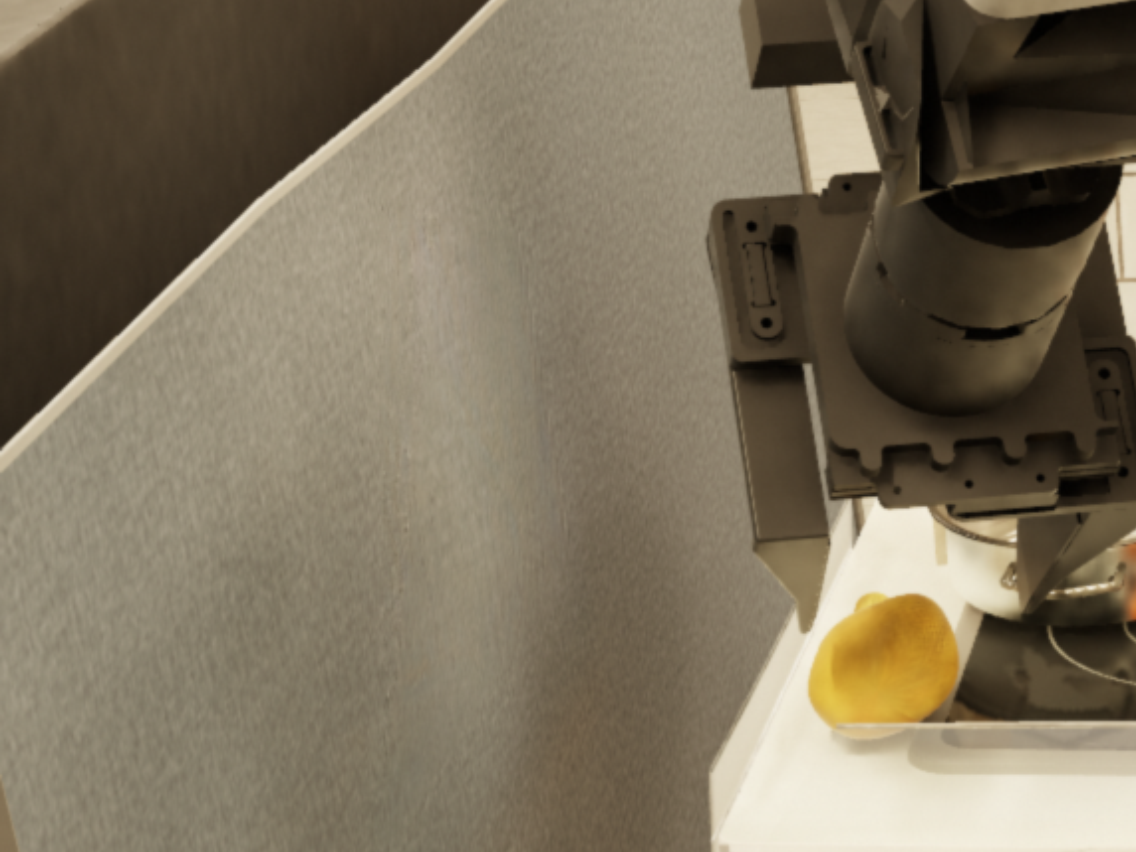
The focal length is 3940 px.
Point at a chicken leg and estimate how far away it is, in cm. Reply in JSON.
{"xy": [882, 662], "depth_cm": 115.7}
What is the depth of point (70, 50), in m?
1.199
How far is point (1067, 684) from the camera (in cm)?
120.0
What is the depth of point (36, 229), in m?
1.173
